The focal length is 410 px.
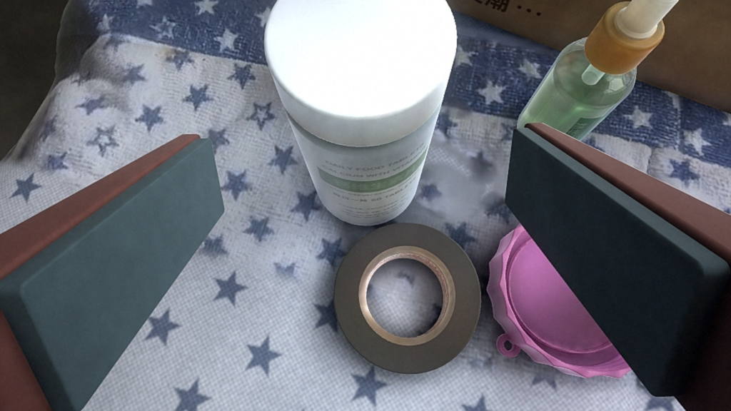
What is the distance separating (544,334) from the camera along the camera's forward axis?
0.569 ft

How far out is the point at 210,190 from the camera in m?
0.10

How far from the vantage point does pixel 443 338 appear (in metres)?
0.16

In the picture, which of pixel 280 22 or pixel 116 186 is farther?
pixel 280 22

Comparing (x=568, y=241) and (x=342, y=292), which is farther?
(x=342, y=292)

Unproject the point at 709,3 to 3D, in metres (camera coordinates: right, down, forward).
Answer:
(0.136, -0.080, 0.162)

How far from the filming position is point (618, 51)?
0.13m

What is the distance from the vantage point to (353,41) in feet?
0.34

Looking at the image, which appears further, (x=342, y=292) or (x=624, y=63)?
(x=342, y=292)

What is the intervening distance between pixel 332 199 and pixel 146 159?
90 mm

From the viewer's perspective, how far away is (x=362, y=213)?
0.556 ft

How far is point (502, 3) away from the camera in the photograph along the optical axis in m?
0.21

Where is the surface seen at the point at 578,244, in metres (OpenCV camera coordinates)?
(0.035, 0.006, 0.067)

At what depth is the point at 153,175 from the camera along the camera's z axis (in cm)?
7.3

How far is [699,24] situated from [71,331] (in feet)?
0.76

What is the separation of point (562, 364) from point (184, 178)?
146 millimetres

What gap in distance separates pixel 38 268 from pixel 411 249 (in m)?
0.14
